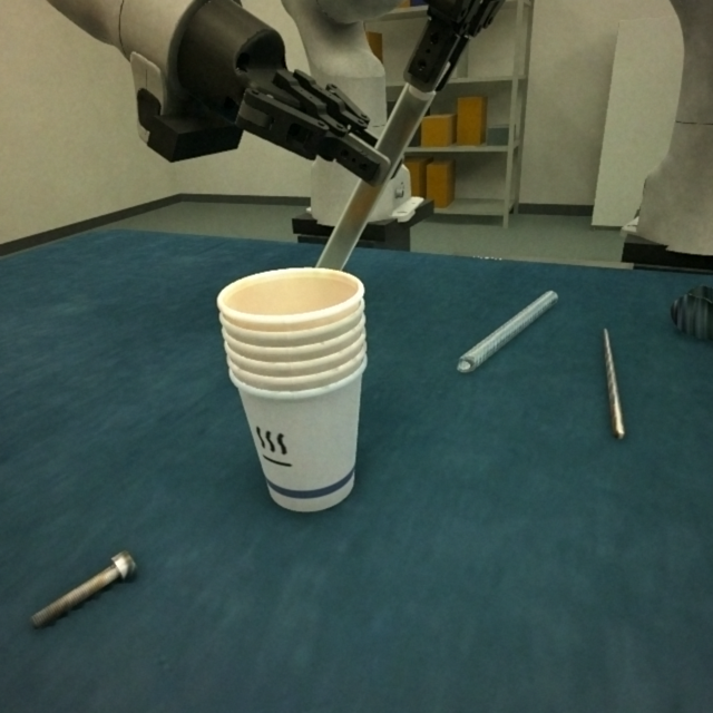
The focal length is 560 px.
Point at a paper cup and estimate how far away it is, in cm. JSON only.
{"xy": [312, 298], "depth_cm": 32.1}
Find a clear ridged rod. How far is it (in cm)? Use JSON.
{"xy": [464, 361], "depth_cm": 46.0}
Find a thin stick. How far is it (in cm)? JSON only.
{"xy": [621, 432], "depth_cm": 36.1}
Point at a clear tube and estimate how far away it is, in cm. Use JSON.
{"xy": [402, 136], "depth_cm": 39.1}
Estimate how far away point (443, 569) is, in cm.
27.5
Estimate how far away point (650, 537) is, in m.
0.288
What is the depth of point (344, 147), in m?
0.395
